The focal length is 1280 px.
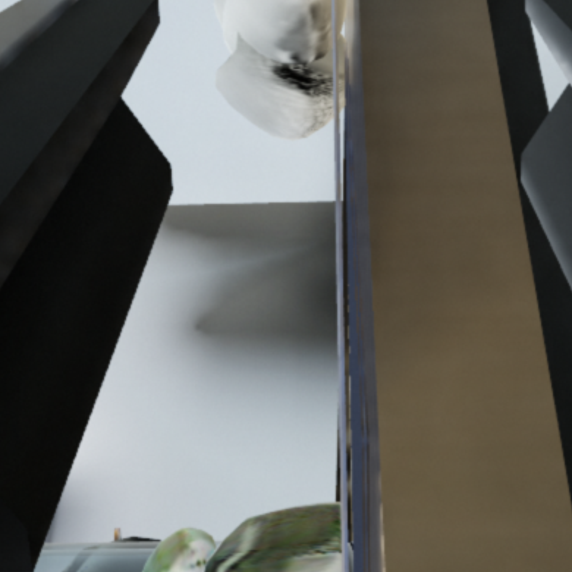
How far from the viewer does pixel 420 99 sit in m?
0.23

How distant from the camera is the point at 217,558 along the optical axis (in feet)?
1.78

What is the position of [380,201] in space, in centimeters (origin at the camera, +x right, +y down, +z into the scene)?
(1.6, -1.4, 21.1)

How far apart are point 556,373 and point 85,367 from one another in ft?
0.83

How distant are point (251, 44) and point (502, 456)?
0.33 metres

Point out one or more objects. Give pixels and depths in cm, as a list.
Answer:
- green snack bag [185, 550]: 54.5 cm

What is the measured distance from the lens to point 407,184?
0.21 metres

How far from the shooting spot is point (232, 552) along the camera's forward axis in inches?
21.49

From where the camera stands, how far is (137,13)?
0.374 ft

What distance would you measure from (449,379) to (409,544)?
28 millimetres

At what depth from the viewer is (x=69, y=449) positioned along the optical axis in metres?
0.08

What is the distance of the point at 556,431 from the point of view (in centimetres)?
17.7

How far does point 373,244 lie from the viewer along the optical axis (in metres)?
0.20

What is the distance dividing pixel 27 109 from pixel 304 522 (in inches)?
19.25

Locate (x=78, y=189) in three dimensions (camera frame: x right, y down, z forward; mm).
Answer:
(-17, -8, 103)
